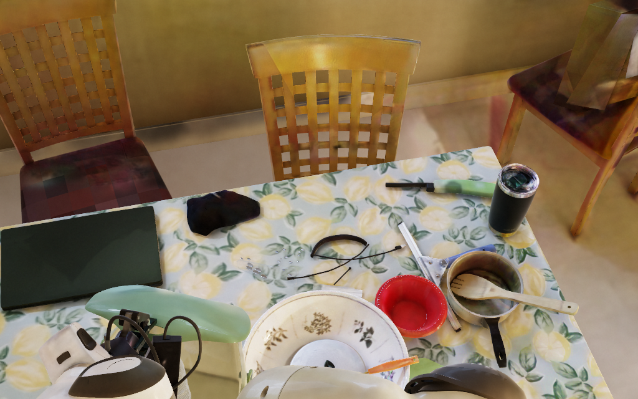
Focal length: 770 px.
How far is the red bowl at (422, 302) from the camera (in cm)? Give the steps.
Actual size ≈ 14.9 cm
Edges: (390, 278), (436, 330)
Apparent size = √((436 - 390)² + (330 - 278)²) = 69 px
Distance from the camera = focal length · actual size / apparent size = 770 · 14.9 / 69 = 166.3 cm
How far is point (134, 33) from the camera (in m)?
2.470
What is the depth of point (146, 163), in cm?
231.1
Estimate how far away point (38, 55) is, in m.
2.446
